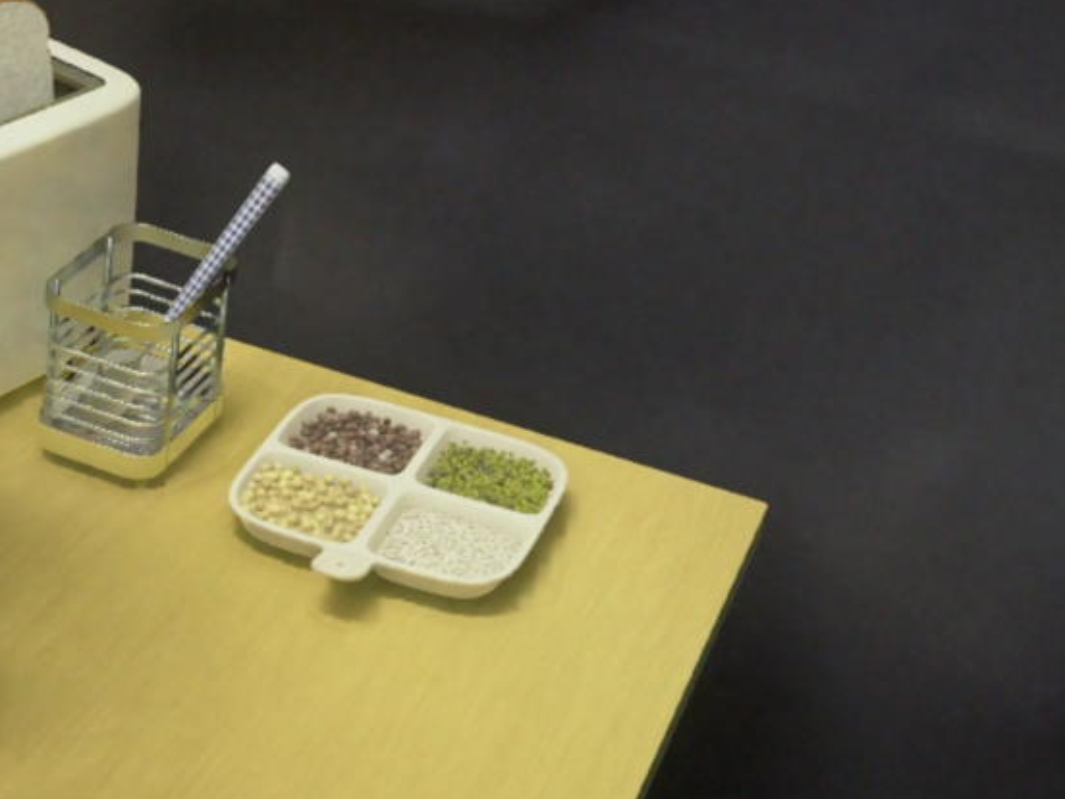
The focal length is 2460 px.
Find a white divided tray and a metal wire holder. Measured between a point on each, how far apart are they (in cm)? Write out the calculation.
White divided tray: pixel (460, 495), depth ≈ 132.9 cm
Metal wire holder: pixel (116, 446), depth ≈ 133.5 cm
Difference across the image ≈ 18.8 cm
Depth difference = 133.5 - 132.9 = 0.6 cm
Straight-line distance = √(difference across the image² + depth difference²) = √(18.8² + 0.6²) = 18.8 cm
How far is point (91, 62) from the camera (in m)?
1.380
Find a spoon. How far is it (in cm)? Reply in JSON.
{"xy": [213, 267], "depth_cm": 133.2}
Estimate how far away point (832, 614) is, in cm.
148.0
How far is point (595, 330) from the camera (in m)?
1.484
